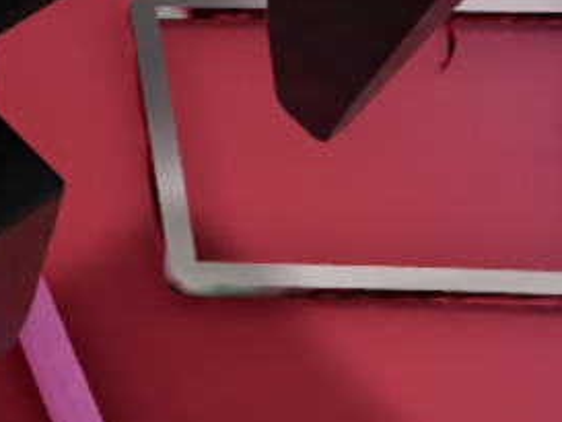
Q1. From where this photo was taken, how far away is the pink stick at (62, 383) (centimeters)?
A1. The depth is 53.6 centimetres.

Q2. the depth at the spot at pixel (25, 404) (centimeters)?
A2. Roughly 54.2 centimetres.

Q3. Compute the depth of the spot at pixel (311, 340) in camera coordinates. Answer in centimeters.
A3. That's 55.0 centimetres.

